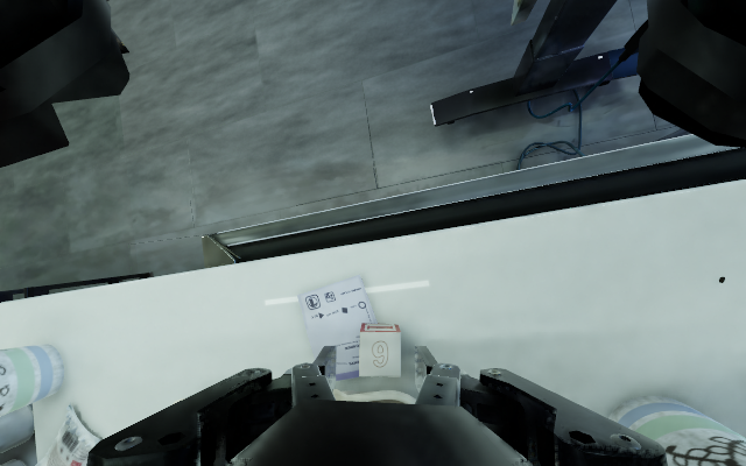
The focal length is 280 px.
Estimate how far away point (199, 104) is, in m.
1.363
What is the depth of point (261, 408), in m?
0.110
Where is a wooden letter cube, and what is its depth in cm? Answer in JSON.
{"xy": [374, 344], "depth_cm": 19.3}
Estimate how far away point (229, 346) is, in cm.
26.0
